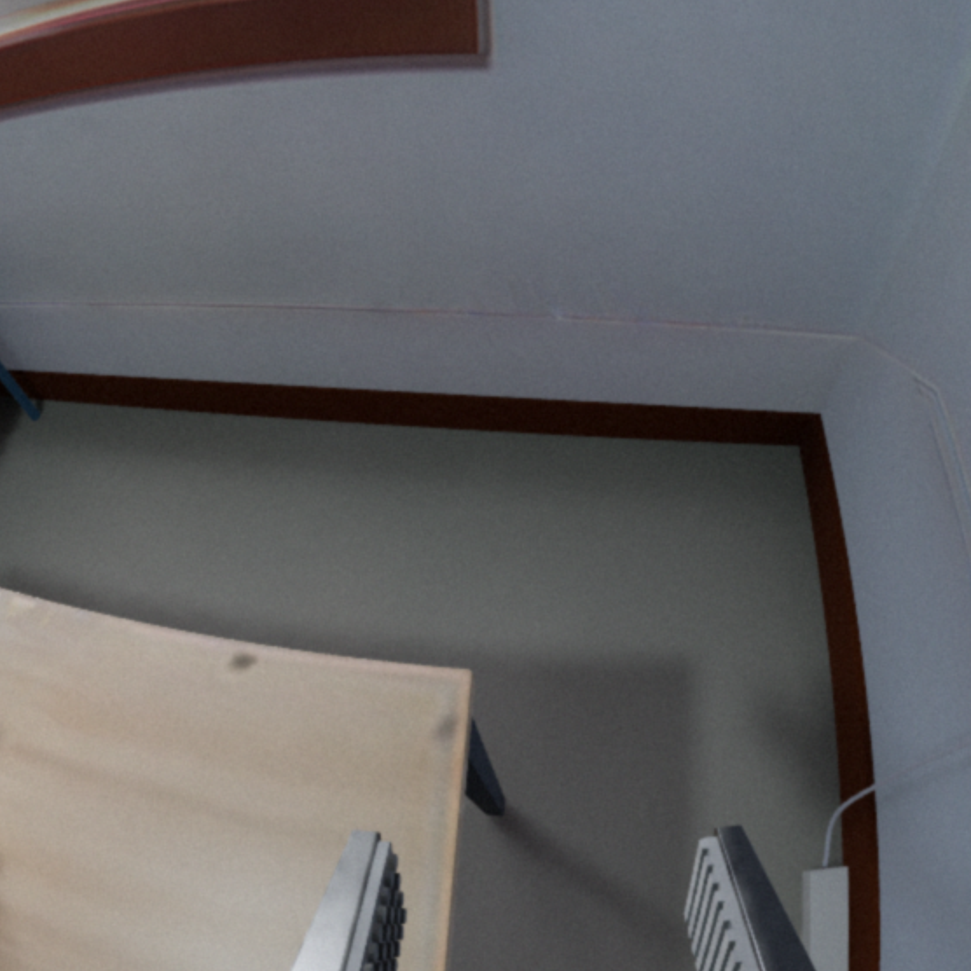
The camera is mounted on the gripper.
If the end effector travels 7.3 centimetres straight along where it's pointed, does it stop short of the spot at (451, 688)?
Yes

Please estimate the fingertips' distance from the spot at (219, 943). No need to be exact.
Around 0.22 metres

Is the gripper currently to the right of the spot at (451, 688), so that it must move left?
Yes

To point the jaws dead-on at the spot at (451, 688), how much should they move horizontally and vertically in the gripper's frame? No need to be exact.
Left by 0.04 metres, then down by 0.07 metres

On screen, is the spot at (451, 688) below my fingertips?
No

